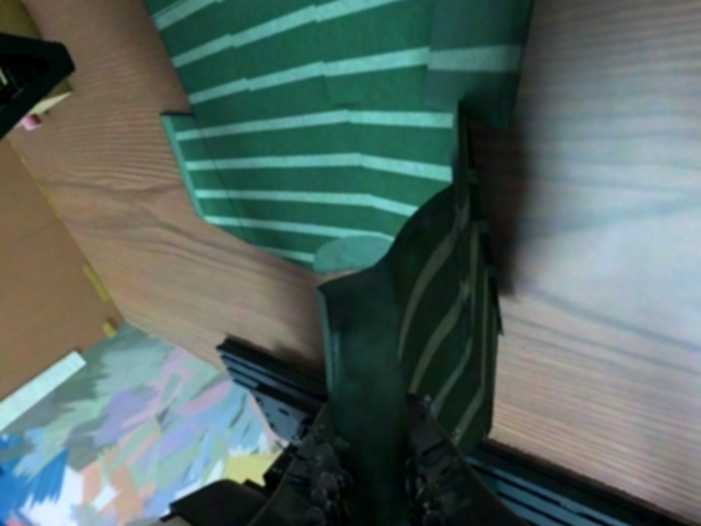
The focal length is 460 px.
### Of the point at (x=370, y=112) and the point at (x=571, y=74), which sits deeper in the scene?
the point at (x=370, y=112)

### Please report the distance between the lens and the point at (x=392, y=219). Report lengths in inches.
10.5 inches

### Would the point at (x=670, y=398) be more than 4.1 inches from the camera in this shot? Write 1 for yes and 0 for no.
1

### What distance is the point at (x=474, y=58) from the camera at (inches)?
5.5 inches

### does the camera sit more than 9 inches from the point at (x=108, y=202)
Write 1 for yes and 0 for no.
1

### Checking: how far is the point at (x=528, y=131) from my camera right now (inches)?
7.9 inches

